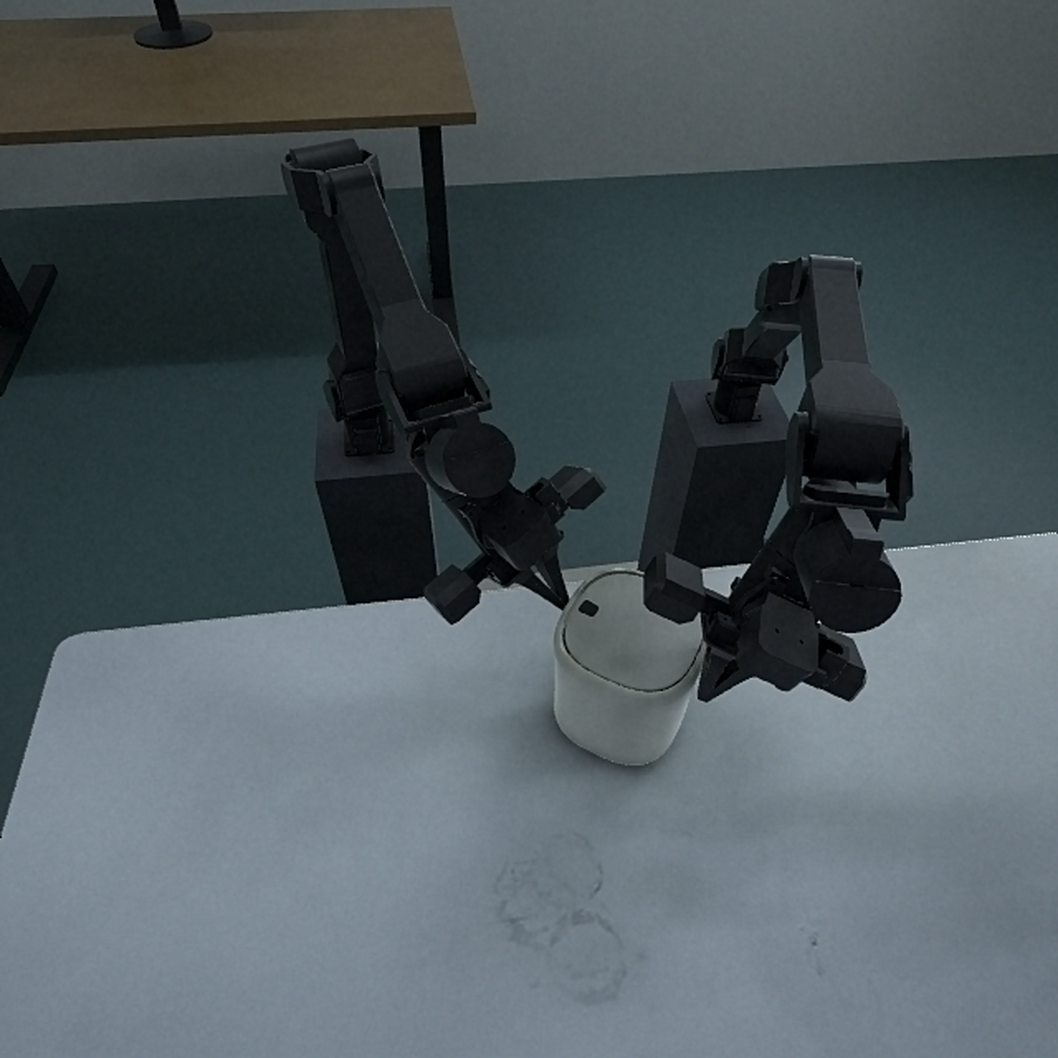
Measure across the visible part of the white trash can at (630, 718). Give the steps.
True span ≈ 11.8 cm
Endpoints: (554, 706), (679, 727)
Apparent span = √((679 − 554)² + (727 − 706)²) = 127 px
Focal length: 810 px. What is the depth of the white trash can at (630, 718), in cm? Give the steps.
Distance = focal length × true span ÷ apparent span = 810 × 11.8 ÷ 127 = 75.3 cm
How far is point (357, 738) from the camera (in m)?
0.788
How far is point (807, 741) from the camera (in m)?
0.792
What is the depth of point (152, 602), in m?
1.820
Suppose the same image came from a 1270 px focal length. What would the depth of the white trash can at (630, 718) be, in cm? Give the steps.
Distance = focal length × true span ÷ apparent span = 1270 × 11.8 ÷ 127 = 118.0 cm
